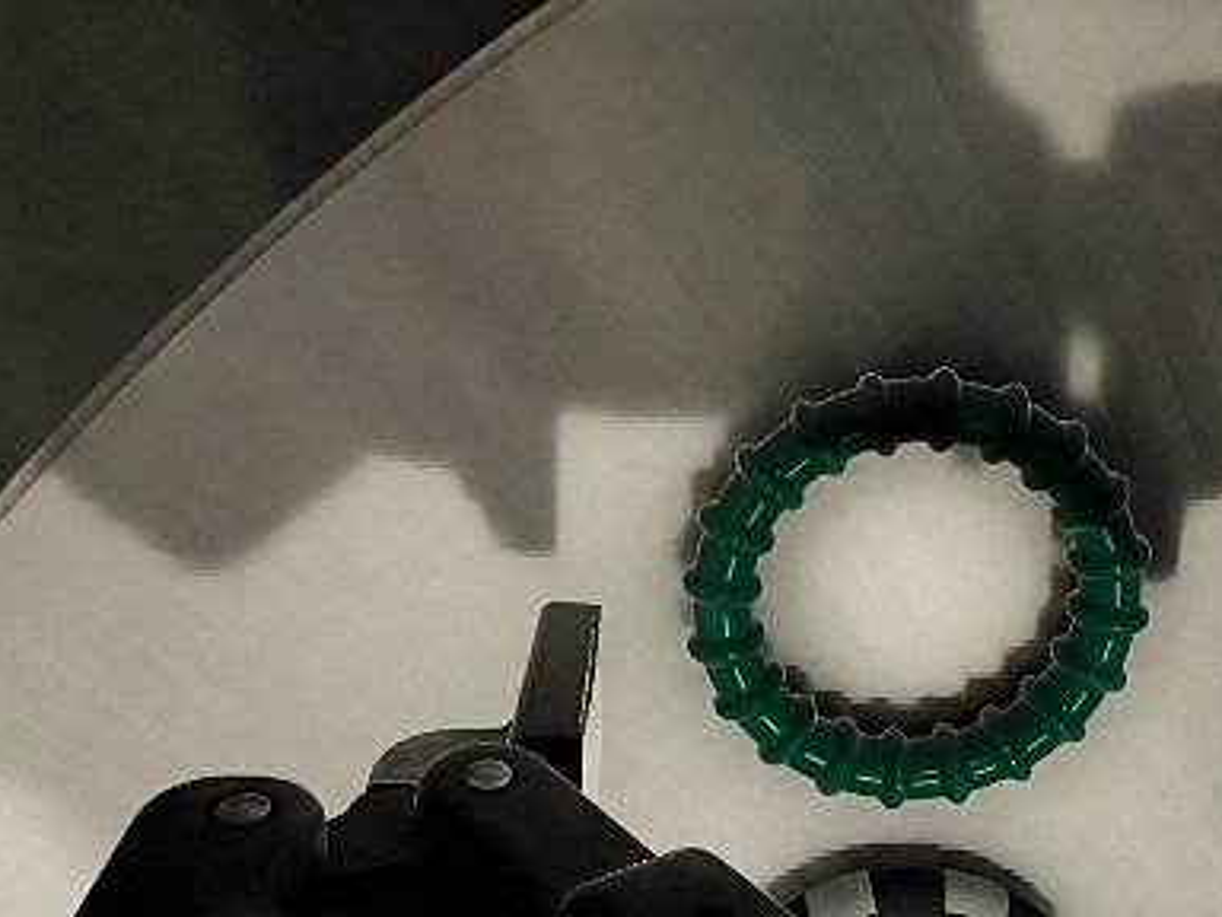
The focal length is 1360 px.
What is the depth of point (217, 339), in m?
0.181
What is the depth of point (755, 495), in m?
0.178
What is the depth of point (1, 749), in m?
0.199
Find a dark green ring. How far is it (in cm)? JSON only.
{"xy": [784, 730], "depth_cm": 18.8}
